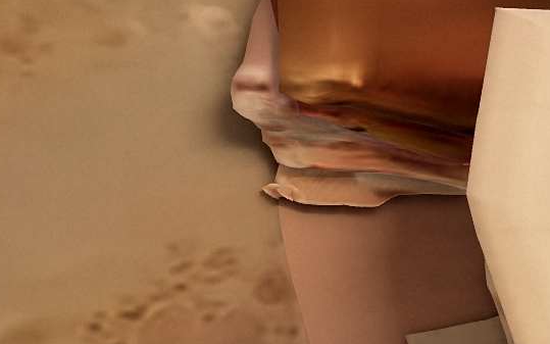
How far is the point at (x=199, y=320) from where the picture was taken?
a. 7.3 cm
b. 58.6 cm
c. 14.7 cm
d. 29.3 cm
b
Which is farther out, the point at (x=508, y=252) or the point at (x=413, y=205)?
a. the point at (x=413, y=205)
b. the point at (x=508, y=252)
a
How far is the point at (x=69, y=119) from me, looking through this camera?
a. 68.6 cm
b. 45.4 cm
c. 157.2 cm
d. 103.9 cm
a
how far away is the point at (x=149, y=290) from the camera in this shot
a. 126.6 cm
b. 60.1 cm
b
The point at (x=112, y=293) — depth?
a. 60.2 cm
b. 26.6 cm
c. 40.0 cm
a
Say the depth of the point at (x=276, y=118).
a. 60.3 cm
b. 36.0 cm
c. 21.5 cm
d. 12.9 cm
a
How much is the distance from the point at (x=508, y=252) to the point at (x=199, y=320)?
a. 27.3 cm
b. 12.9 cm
a
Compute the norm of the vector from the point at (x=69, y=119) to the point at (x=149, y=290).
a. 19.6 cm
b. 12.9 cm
a
